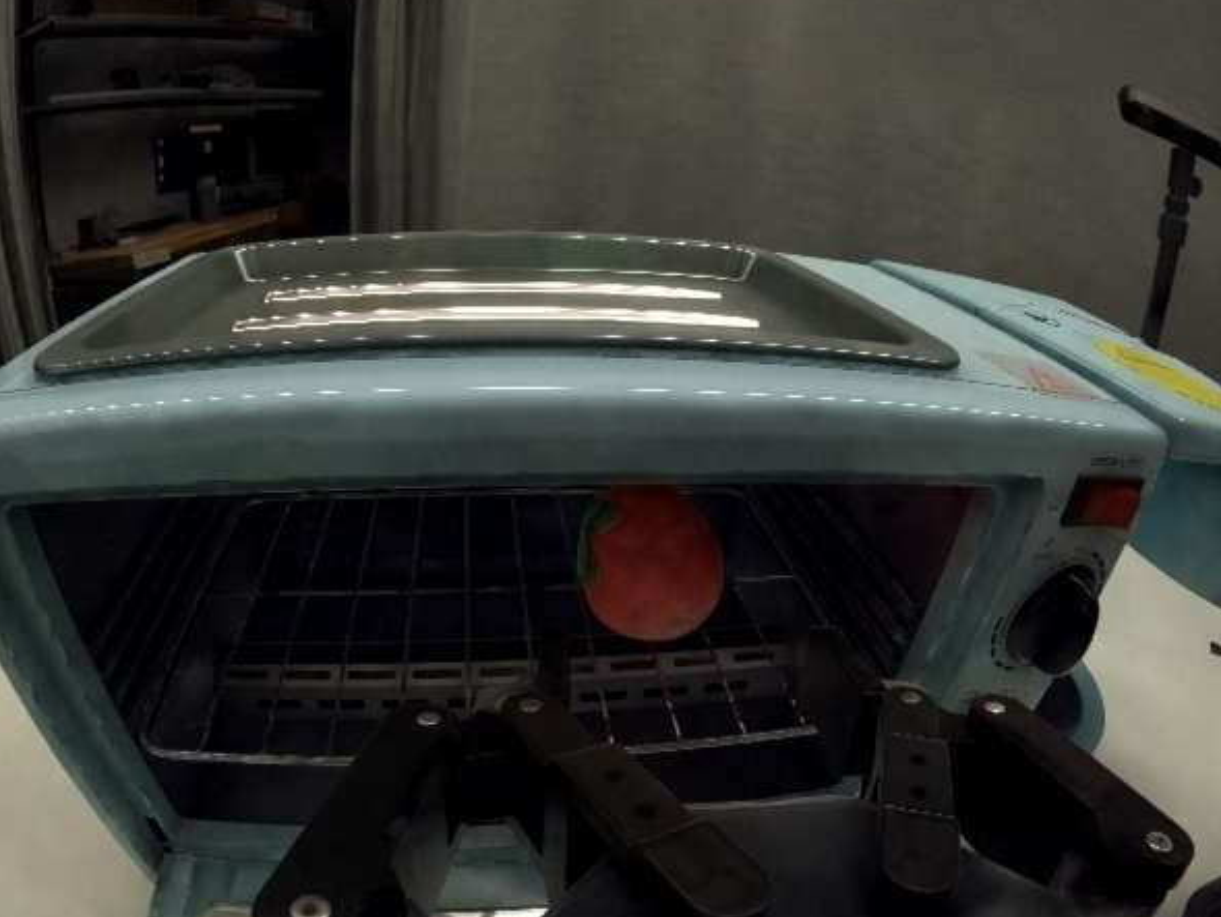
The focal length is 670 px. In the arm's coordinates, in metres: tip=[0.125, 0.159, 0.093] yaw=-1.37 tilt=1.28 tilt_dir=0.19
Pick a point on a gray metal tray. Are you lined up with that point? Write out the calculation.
Gray metal tray: pixel (516, 268)
Spot straight below the gripper: (647, 818)
Error right in the picture: about -0.054 m
Error up in the picture: about 0.130 m
Picture right, in the arm's axes = (cos(yaw), sin(yaw)) = (cos(-1.37), sin(-1.37)) = (0.199, -0.980)
Picture up, in the arm's axes = (-sin(yaw), cos(yaw)) = (0.980, 0.199)
Move = error right * picture right + error up * picture up = -0.054 * (0.199, -0.980) + 0.130 * (0.980, 0.199) = (0.117, 0.079) m
New position = tip + move = (0.125, 0.159) + (0.117, 0.079) = (0.242, 0.238) m
Length of the move = sqrt(0.117^2 + 0.079^2) = 0.141 m
Lined up (within 0.02 m)? 0.141 >= 0.02, so no
